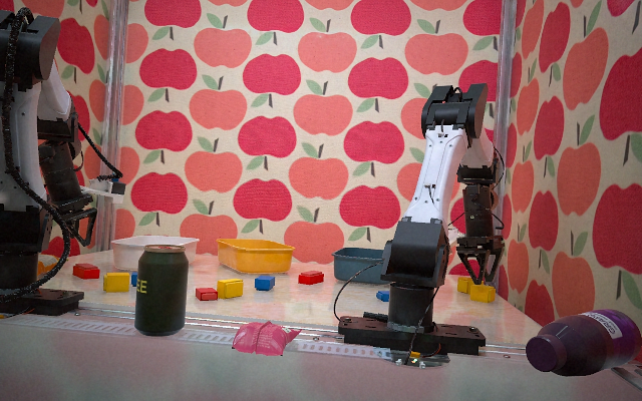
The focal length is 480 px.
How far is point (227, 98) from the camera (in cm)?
154.5
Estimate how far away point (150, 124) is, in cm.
155.9
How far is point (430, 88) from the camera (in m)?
1.475
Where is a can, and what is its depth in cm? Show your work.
Location: (159, 309)
Edges: (158, 336), (164, 244)
Span in the image = √((164 − 158)² + (336 − 244)²) = 92 px
Physical span ≈ 12.1 cm
Depth = focal length × physical span ÷ span in the image = 480 × 12.1 ÷ 92 = 63.1 cm
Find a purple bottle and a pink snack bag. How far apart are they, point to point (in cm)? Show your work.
Purple bottle: pixel (613, 346), depth ≈ 56.4 cm
Pink snack bag: pixel (273, 338), depth ≈ 59.5 cm
Gap across the image ≈ 40.4 cm
Depth gap = 59.5 − 56.4 = 3.1 cm
Distance = √(gap across the image² + depth gap²) = √(40.4² + 3.1²) = 40.5 cm
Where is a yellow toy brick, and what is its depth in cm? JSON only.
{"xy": [486, 293], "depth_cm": 101.4}
